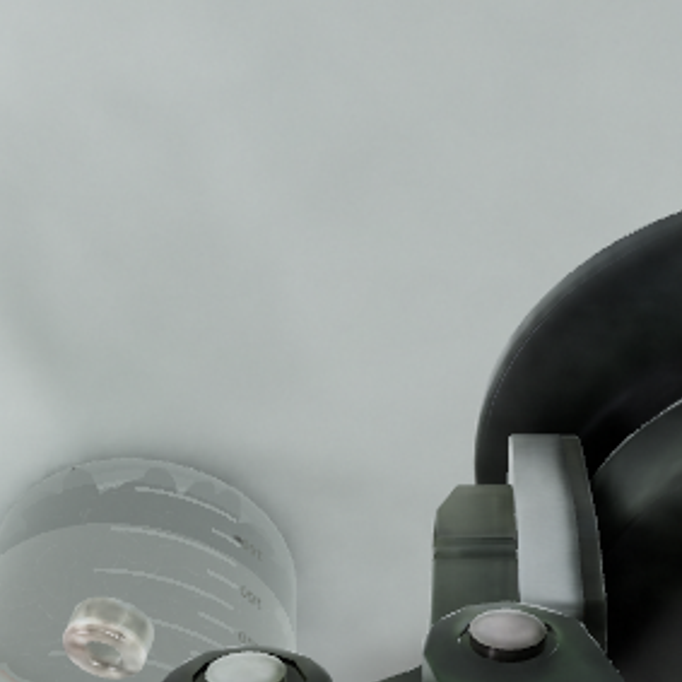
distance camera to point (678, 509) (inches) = 5.6
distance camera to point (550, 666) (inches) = 4.6
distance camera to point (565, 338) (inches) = 6.2
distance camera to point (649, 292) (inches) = 6.1
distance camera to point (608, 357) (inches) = 6.2
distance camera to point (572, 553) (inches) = 5.3
